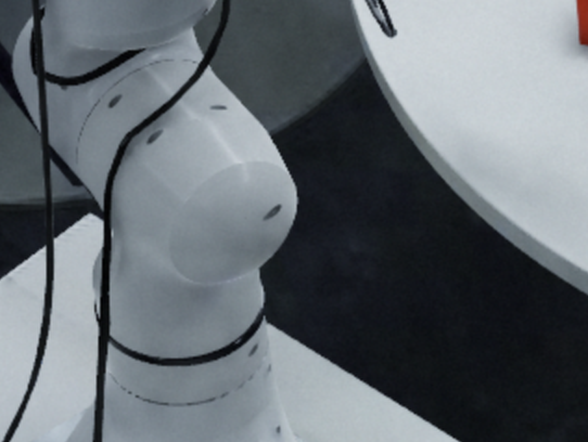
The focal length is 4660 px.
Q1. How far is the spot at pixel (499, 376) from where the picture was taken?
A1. approximately 14.3 ft

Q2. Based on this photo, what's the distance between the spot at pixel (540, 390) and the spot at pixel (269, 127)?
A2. approximately 1.5 ft

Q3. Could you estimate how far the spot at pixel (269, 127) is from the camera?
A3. approximately 15.2 ft

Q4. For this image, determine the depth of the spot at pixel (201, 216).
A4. approximately 9.5 ft

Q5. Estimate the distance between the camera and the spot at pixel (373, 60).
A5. approximately 11.8 ft

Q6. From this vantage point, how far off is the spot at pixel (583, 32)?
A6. approximately 11.7 ft

